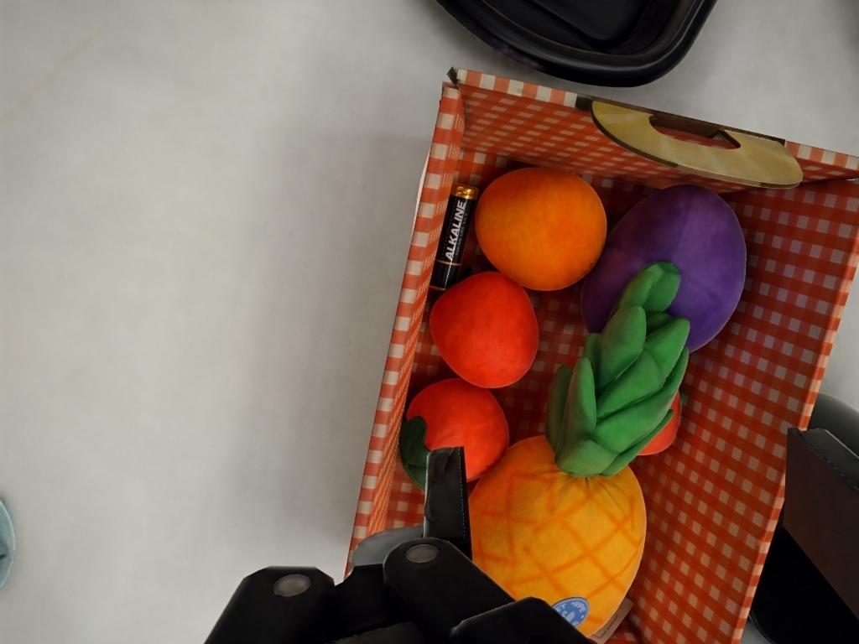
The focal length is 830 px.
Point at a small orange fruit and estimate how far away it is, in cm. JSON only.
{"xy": [557, 243], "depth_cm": 35.2}
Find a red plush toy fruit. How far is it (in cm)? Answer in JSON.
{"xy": [499, 334], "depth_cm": 35.6}
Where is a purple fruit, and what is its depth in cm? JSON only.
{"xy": [683, 269], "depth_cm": 34.5}
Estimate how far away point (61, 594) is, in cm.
41.2
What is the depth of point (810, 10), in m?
0.41
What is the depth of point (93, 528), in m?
0.41
